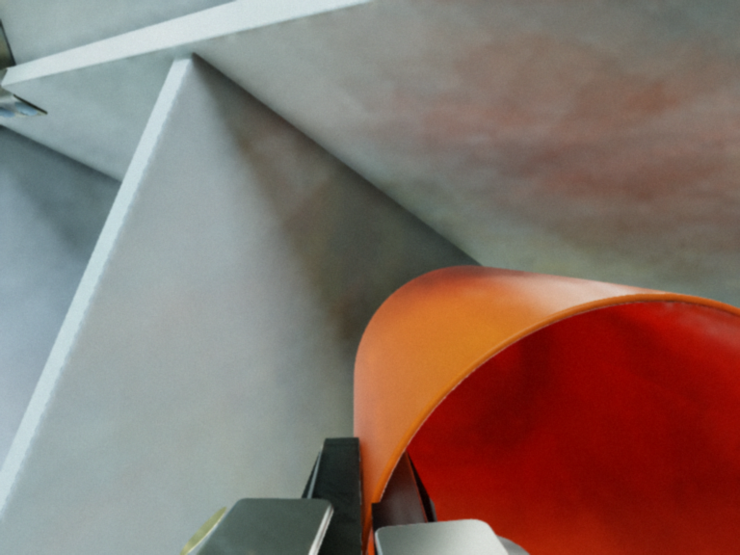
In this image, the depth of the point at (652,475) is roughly 120 mm.
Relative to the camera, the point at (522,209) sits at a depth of 156 mm.
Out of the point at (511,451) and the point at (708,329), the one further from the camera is the point at (511,451).
